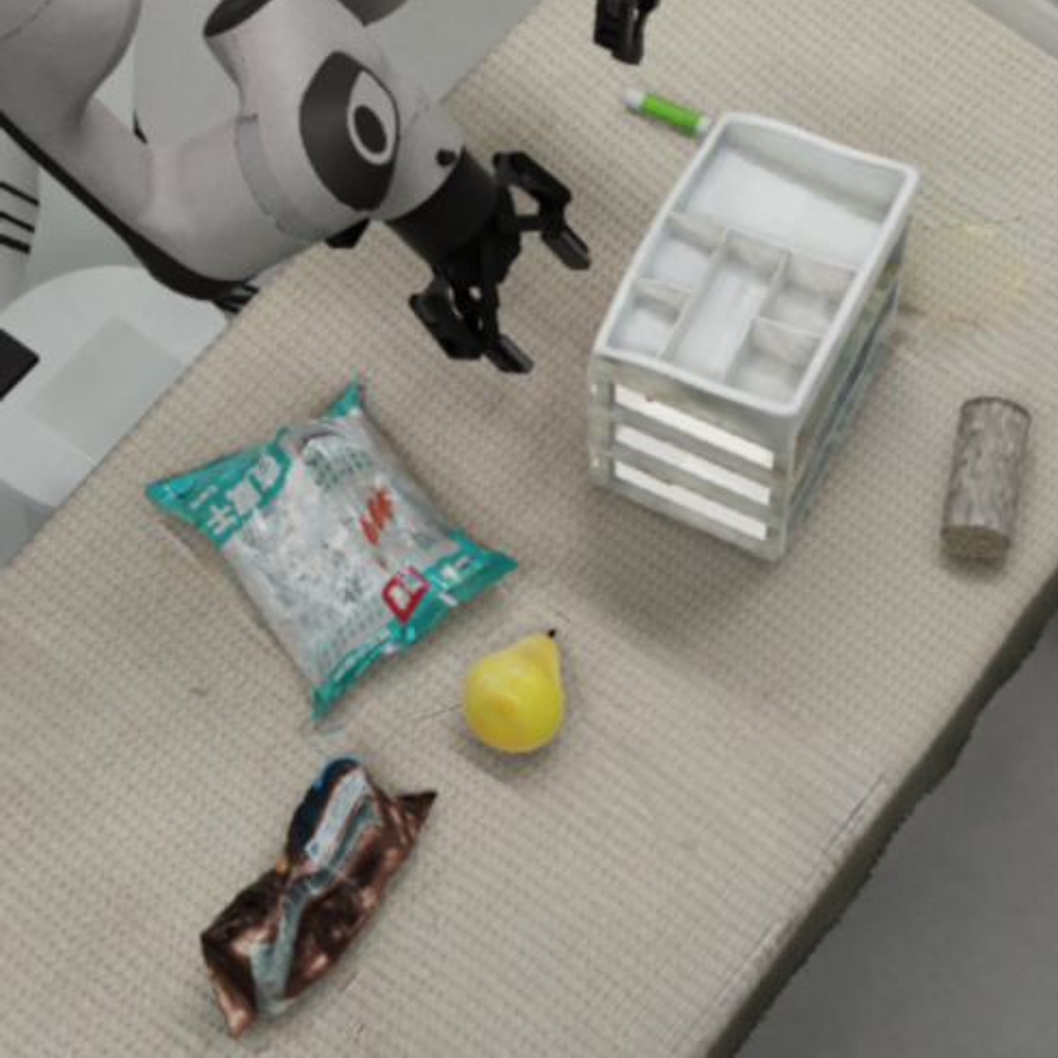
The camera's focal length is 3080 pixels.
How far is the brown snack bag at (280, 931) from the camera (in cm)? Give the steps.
True size ≈ 18.6 cm
Opposite edges: (222, 1012), (386, 788)
Size in the image = √((386 − 222)² + (1012 − 788)²) = 278 px
Distance from the camera = focal length × true size ÷ size in the image = 3080 × 18.6 ÷ 278 = 206.1 cm
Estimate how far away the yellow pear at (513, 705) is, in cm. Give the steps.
True size ≈ 7.3 cm
Opposite edges: (506, 648), (519, 750)
Size in the image = √((519 − 506)² + (750 − 648)²) = 103 px
Distance from the camera = focal length × true size ÷ size in the image = 3080 × 7.3 ÷ 103 = 218.3 cm
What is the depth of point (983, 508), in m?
2.25
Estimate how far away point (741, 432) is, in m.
2.10
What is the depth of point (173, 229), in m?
1.94
